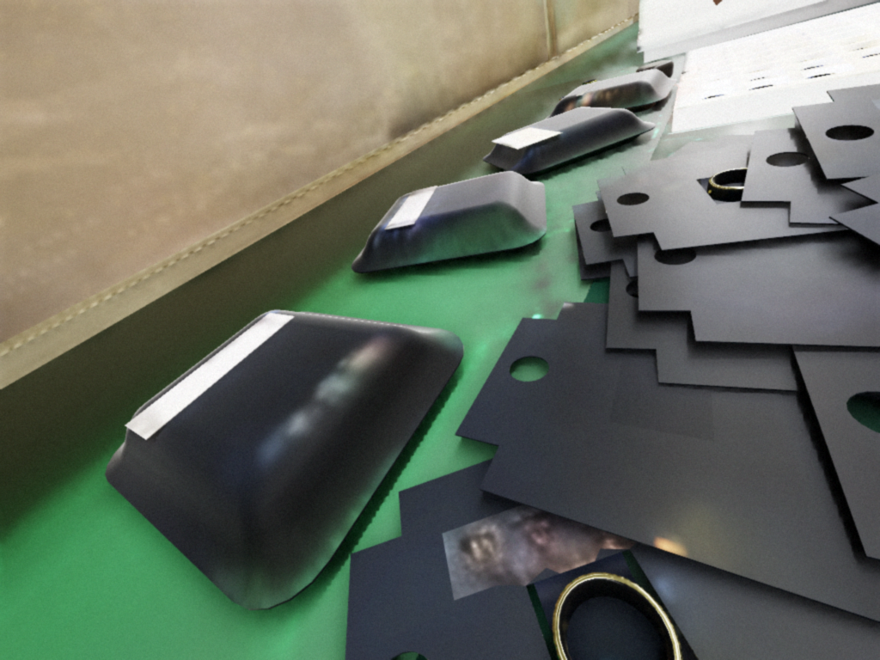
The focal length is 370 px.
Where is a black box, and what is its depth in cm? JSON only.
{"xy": [443, 229], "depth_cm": 23.8}
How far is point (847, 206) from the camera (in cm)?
14.1
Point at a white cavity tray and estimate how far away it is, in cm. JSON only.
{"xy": [817, 36], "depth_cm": 38.5}
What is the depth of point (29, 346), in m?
0.30
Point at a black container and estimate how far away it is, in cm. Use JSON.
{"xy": [278, 504], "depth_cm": 10.6}
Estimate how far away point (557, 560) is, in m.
0.09
